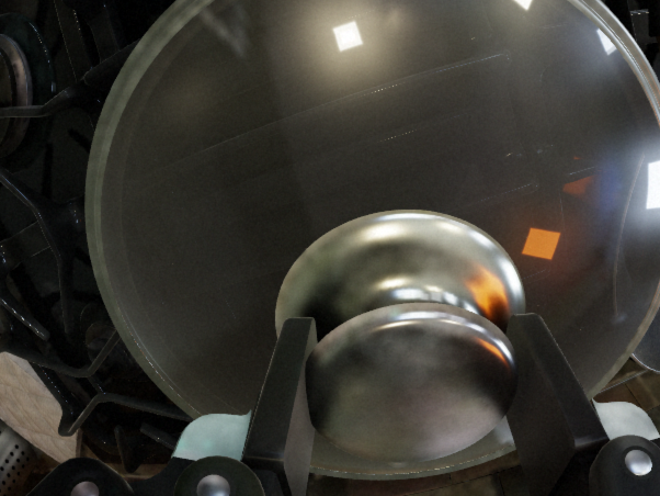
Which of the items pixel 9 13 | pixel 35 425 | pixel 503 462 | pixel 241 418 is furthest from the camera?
pixel 35 425

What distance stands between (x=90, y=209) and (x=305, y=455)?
91mm

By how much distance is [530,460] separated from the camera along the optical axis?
6.2 centimetres

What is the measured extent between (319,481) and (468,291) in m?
0.352

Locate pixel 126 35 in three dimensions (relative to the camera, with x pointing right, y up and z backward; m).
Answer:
(-0.131, 0.130, -0.204)

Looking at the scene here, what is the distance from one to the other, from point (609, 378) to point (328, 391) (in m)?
0.118

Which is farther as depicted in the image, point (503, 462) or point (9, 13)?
point (503, 462)

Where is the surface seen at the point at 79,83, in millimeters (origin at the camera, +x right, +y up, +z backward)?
(-142, 88, -180)

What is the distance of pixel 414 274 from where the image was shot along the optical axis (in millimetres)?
79

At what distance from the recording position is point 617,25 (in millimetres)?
70

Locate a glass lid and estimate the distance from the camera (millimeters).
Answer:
(296, 132), 79 millimeters

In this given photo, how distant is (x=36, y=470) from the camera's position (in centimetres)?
46.7

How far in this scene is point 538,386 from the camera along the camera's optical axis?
2.44 inches

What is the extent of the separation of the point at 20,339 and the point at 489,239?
0.392m

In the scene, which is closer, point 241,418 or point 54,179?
point 241,418

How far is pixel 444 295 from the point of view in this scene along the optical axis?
7.9cm

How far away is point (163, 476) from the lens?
50mm

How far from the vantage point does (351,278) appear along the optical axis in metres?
0.082
